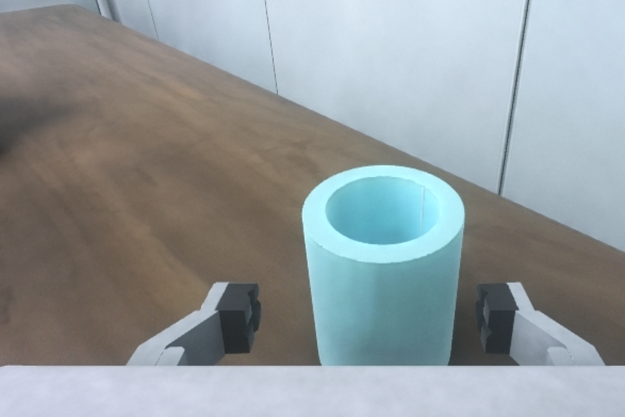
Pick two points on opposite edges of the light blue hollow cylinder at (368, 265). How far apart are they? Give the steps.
Actual span ≈ 5.8 cm
Opposite edges: (307, 265), (459, 265)
Apparent span = 459 − 307 = 152 px
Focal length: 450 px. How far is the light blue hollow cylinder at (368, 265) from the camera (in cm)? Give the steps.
Depth = focal length × actual span / apparent span = 450 × 5.8 / 152 = 17.2 cm
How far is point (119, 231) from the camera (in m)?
0.29
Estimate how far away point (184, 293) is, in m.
0.25
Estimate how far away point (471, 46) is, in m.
0.38
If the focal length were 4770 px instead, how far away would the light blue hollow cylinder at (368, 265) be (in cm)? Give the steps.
Depth = focal length × actual span / apparent span = 4770 × 5.8 / 152 = 182.0 cm
